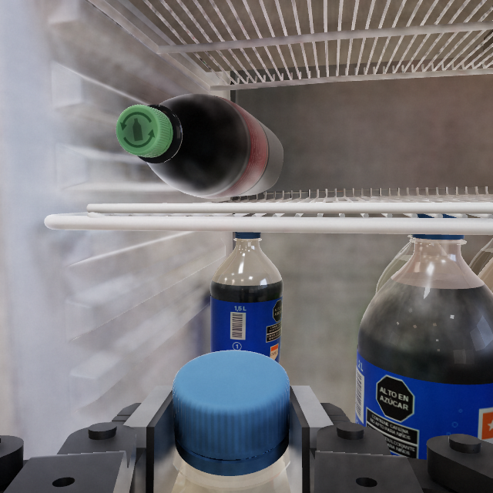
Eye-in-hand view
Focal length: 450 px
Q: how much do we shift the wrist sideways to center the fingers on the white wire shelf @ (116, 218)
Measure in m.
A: 0.060 left
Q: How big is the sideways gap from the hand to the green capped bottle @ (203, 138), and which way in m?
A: 0.025 left
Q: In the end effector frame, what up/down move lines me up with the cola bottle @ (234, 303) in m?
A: 0.011 up
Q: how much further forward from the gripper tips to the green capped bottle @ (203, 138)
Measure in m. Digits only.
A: 0.174
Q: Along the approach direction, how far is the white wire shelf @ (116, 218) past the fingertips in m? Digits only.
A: 0.098
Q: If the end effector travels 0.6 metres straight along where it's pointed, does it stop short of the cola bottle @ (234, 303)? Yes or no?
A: no
